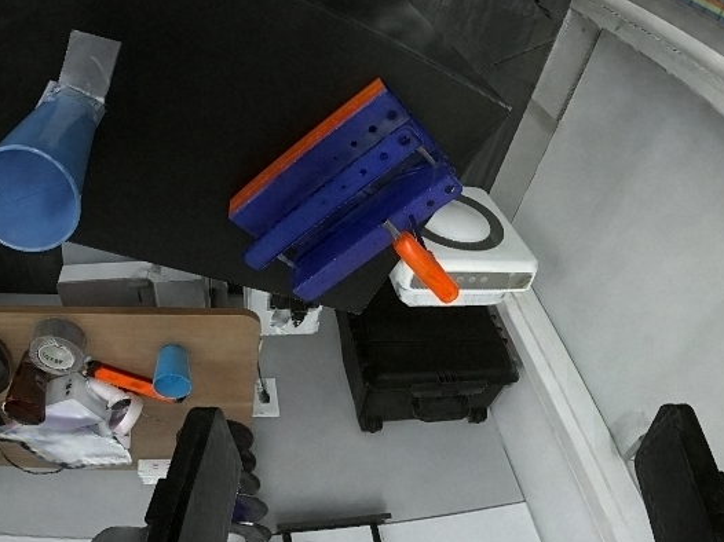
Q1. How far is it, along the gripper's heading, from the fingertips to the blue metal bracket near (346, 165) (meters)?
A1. approximately 0.370 meters

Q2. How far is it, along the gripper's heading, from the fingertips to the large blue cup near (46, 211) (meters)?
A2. approximately 0.242 meters

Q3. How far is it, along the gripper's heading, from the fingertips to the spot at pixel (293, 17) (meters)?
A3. approximately 0.378 meters

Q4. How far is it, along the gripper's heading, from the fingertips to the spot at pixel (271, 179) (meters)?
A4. approximately 0.355 meters

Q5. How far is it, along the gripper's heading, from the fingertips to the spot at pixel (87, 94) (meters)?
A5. approximately 0.331 meters

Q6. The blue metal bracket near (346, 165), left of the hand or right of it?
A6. left

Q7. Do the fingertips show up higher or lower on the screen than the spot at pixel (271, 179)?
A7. lower

